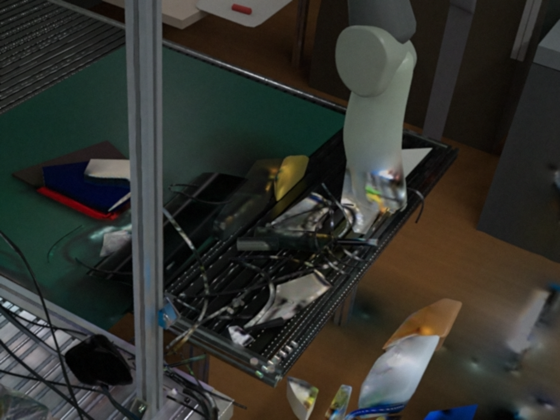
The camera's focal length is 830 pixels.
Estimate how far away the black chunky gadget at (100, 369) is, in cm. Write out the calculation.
True span ≈ 9.1 cm
Edge pixels: (81, 341), (112, 386)
Span in the image = √((112 - 81)² + (386 - 341)²) = 55 px
Depth = focal length · true span / span in the image = 830 · 9.1 / 55 = 137.3 cm
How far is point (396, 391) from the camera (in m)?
1.62
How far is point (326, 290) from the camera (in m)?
1.64
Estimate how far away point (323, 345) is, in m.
2.48
